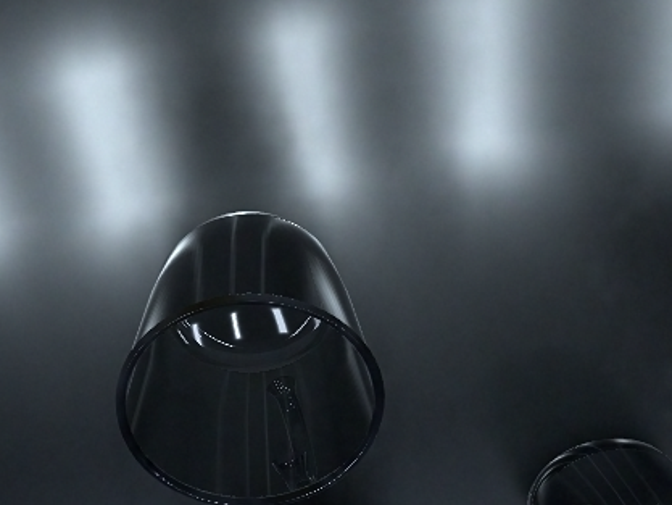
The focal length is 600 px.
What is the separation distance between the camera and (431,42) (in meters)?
0.143

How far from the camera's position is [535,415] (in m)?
0.204

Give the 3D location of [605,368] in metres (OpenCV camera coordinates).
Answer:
(0.078, 0.033, 0.199)

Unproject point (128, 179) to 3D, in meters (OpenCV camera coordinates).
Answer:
(-0.054, -0.019, 0.148)

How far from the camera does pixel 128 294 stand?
0.538ft

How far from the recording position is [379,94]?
0.147 m

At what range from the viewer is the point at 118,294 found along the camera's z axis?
0.536ft

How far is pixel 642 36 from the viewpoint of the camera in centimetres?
15.0

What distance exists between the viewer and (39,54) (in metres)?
0.130

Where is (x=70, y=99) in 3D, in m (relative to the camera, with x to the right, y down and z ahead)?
(-0.065, -0.038, 0.136)

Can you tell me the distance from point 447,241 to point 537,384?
0.195 ft

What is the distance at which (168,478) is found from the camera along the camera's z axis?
0.131 m

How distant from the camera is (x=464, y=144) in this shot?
157 millimetres
